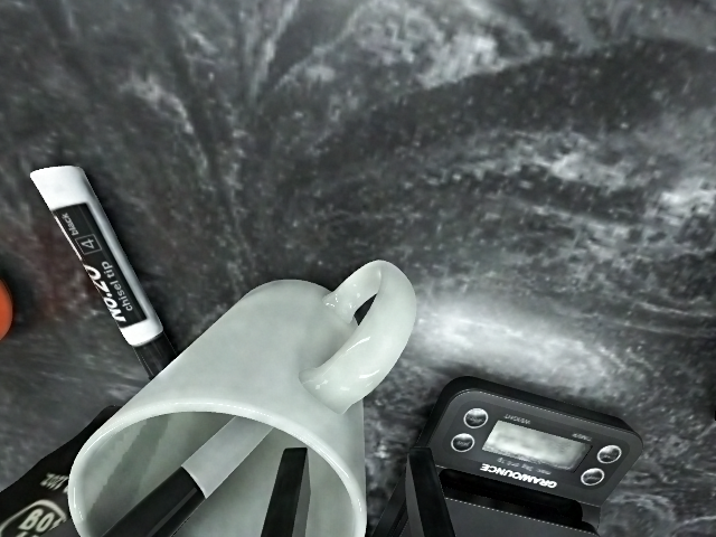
### please estimate depth for the white marker at pixel x=92, y=226
No need to be exact.
About 14cm

### distance from the white marker at pixel x=92, y=226 to the pen at pixel x=232, y=452? No need to be exact.
About 13cm

### How far is the spot at x=331, y=414 from me, looking through this camera? No need to be exact.
About 8cm

### What's the depth of the pen at pixel x=232, y=452 in this frame? No need to be exact.
About 10cm

### quick q: the spot at x=328, y=350 under 4.7cm from the cam?
No

### Say the depth of the spot at x=96, y=265. No need to be exact.
About 14cm

